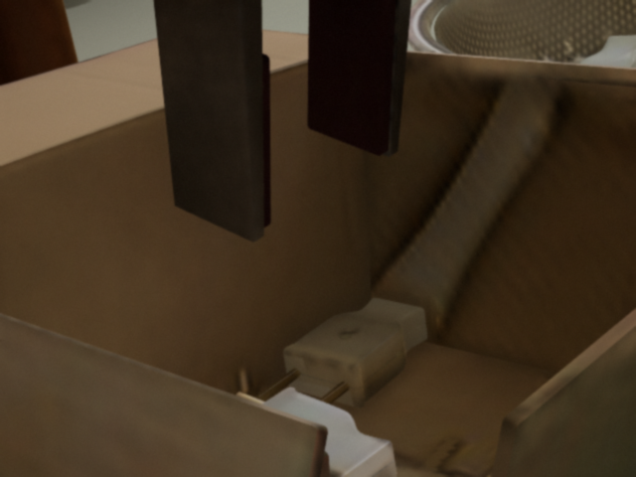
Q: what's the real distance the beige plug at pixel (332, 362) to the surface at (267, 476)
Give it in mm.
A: 198 mm
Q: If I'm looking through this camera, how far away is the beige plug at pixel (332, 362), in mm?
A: 373 mm
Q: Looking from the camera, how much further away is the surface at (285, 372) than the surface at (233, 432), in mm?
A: 212 mm
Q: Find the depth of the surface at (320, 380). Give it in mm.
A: 379 mm
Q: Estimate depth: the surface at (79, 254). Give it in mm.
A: 325 mm
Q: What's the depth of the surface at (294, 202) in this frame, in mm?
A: 381 mm
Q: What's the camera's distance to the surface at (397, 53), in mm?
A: 299 mm
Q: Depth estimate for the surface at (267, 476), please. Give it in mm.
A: 175 mm
